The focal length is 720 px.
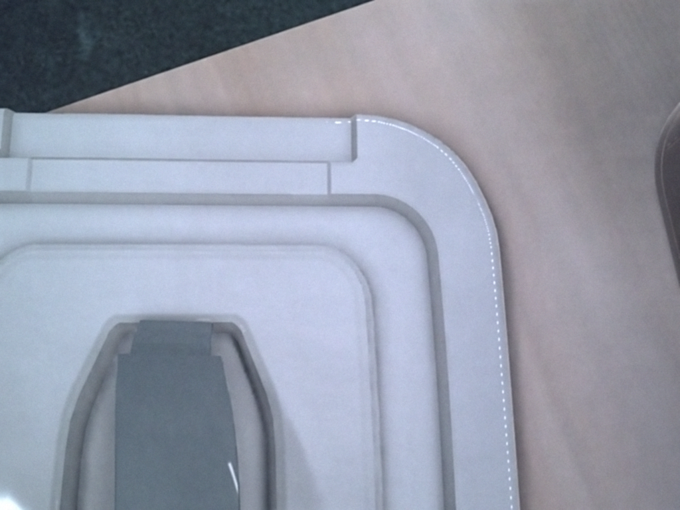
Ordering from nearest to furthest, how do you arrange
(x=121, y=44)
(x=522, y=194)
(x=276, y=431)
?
(x=276, y=431), (x=522, y=194), (x=121, y=44)

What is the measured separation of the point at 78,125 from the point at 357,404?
10.4 centimetres

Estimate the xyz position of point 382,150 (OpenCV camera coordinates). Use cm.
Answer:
(1.2, -2.8, 19.5)

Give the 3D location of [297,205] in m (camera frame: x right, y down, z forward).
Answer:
(-0.011, -0.013, 0.195)

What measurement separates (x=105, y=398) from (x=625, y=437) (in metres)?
0.138

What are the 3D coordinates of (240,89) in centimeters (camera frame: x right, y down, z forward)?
(-2.9, -4.8, 20.9)

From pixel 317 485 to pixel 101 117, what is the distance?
111 mm

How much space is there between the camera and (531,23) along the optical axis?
22.0cm

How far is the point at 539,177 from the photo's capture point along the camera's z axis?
0.689ft

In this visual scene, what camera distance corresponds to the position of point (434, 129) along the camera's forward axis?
0.211 m

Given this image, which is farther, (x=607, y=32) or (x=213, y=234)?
(x=607, y=32)

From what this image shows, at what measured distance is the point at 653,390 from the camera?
0.654 feet

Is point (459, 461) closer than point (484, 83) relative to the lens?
Yes

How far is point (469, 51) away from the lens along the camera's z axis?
217 mm

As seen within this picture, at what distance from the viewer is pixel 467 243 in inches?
7.52

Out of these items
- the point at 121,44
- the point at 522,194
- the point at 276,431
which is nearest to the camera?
the point at 276,431

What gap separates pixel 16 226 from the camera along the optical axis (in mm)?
189

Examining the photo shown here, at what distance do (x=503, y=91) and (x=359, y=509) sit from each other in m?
0.125

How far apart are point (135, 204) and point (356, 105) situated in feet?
0.227

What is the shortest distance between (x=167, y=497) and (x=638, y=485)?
4.95 inches

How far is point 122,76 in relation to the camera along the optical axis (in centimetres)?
84.3

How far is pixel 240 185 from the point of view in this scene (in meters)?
0.191

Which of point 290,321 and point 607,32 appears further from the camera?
point 607,32
